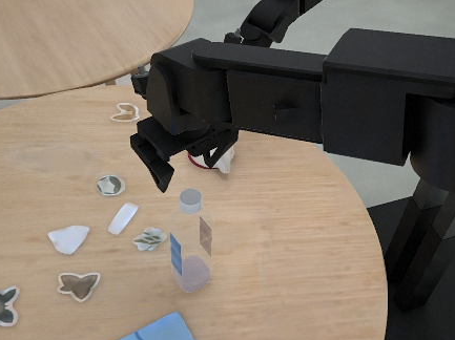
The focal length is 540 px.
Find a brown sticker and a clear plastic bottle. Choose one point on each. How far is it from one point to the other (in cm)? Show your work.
Brown sticker: at (75, 282), depth ≈ 88.0 cm
Clear plastic bottle: at (187, 269), depth ≈ 84.1 cm
Offset across the image ≈ 19.3 cm
Depth offset = 88.0 − 84.1 = 3.9 cm
Straight-line distance = √(offset across the image² + depth offset²) = √(19.3² + 3.9²) = 19.7 cm
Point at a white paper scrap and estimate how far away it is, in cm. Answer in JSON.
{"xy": [74, 233], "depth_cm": 94.3}
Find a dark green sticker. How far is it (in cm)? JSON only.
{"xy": [0, 299], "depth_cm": 84.2}
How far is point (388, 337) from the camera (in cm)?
147.9
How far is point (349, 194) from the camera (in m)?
1.103
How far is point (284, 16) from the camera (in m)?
1.124
